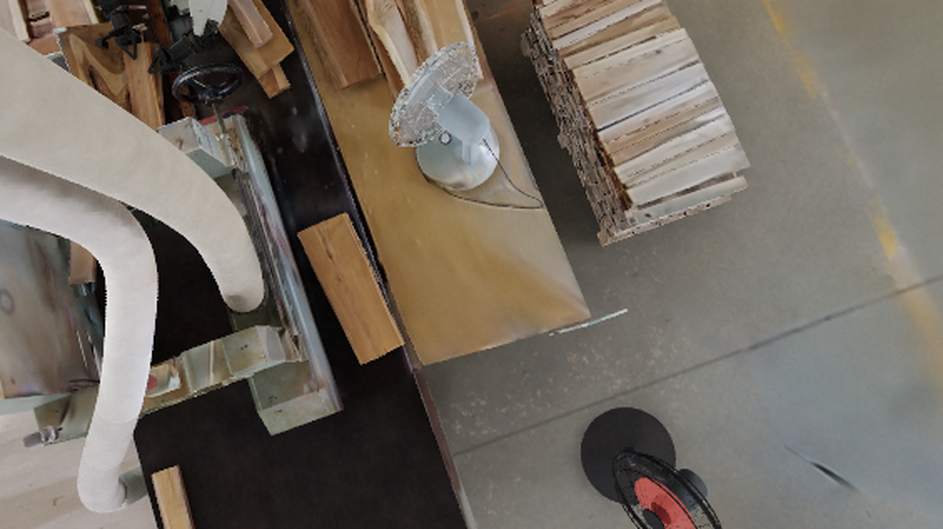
Of the two, the brown plank at pixel (334, 264) and the fan at pixel (459, 124), which one is farther back?
1. the fan
2. the brown plank
Answer: 2
Does the brown plank at pixel (334, 264) measure wider than 0.22 m across?
1. Yes
2. No
Answer: 2
Report the point-to-point distance between the fan at pixel (459, 124) and the brown plank at pixel (334, 264).
1. 1.8 m
2. 1.1 m
3. 0.6 m
4. 3.0 m
Answer: 3
Let me know the length of the brown plank at pixel (334, 264).
1. 0.5 m
2. 0.2 m
Answer: 1
